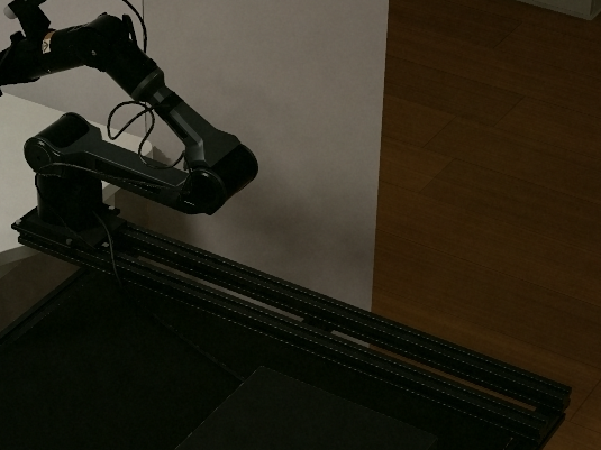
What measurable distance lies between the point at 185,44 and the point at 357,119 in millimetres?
300

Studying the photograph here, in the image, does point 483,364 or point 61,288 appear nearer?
point 483,364

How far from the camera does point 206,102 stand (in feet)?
9.445

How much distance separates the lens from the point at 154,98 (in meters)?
2.416

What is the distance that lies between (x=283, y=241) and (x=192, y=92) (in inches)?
11.99

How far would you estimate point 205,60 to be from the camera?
2836 mm

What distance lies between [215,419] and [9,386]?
0.321 m

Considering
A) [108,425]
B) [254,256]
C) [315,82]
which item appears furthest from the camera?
[254,256]

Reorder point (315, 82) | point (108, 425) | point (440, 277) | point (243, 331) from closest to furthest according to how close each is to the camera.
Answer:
point (108, 425), point (243, 331), point (315, 82), point (440, 277)

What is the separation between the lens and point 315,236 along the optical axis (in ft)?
9.710

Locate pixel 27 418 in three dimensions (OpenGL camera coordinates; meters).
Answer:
(-0.356, -0.252, -2.309)

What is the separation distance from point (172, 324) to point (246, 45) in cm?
53.8

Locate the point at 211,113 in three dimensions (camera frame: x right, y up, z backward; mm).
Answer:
(-145, 181, -2887)

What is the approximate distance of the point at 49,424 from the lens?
7.542ft

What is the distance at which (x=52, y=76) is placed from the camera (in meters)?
2.991

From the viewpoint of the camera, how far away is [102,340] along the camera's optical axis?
8.035ft

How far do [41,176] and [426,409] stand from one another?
2.200 feet

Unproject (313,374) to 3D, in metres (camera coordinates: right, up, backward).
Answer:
(0.018, -0.202, -2.398)

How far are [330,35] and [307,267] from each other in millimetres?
446

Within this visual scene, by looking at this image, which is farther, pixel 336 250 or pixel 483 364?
pixel 336 250

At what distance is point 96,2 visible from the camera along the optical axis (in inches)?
112.63

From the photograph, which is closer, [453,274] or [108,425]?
[108,425]

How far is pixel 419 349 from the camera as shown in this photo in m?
2.421
